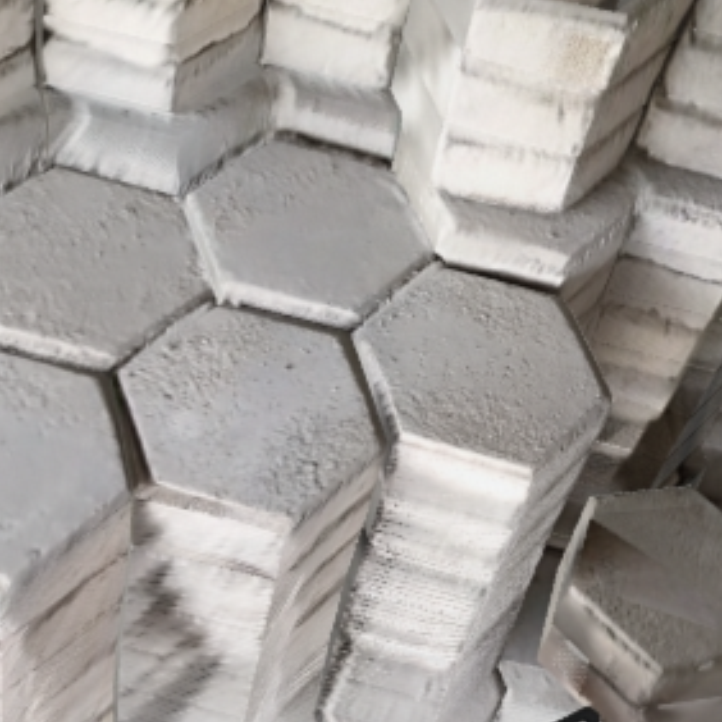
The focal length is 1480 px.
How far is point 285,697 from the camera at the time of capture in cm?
138.9

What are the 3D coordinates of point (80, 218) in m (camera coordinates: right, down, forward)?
(-0.235, -0.119, 1.239)

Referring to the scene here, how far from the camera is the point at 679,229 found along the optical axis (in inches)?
52.40

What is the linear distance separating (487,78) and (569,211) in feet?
0.554

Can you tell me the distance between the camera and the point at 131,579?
1189 mm

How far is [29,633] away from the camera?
112.1 centimetres

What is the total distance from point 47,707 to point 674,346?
2.178 feet

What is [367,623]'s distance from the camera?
4.475 feet

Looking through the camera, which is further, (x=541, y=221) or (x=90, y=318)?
(x=541, y=221)

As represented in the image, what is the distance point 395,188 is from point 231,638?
0.411m

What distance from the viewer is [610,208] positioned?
1288 millimetres

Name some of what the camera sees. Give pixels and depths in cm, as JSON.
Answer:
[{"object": "hexagonal block", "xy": [633, 618], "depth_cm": 144.8}]

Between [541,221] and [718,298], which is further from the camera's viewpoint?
[718,298]

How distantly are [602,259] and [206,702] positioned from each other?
0.520 meters

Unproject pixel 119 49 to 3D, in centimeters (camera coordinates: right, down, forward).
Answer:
(-20.2, -25.9, 121.7)

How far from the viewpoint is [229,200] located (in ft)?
4.174

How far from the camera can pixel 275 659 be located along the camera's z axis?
4.221ft
